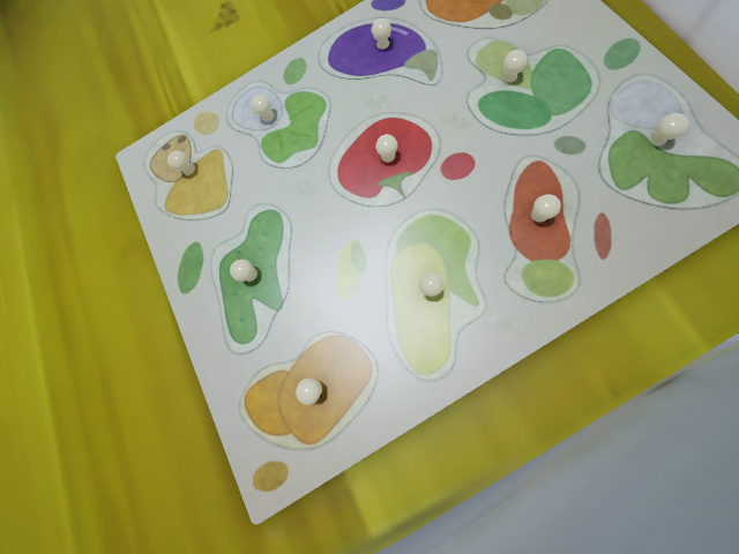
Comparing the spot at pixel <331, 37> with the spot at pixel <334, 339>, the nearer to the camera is the spot at pixel <334, 339>.
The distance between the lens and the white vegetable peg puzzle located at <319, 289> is 17 cm.
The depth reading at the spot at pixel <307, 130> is 19 cm.
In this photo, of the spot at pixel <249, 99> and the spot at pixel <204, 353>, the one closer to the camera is the spot at pixel <204, 353>.
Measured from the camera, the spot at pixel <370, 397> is 15 cm away.
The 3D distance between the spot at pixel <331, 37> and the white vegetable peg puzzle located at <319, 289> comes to 16 cm.
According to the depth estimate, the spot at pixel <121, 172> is 20 cm from the camera.
